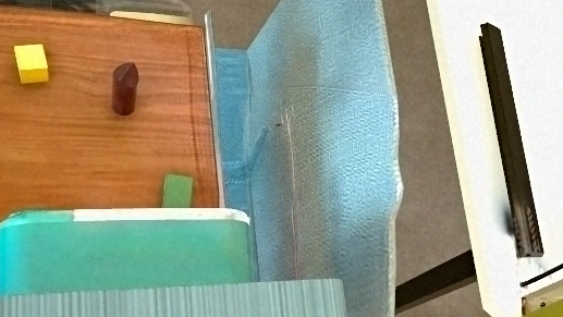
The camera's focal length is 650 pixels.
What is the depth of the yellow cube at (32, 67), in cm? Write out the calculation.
Actual size: about 4.1 cm
Opposite edges: (28, 44), (35, 82)
Apparent size = sqrt((35 - 28)^2 + (82 - 44)^2) = 39 px
Depth = focal length * actual size / apparent size = 650 * 4.1 / 39 = 68.3 cm
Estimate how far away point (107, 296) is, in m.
0.40
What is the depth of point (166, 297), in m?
0.41
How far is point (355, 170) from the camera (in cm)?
79.5
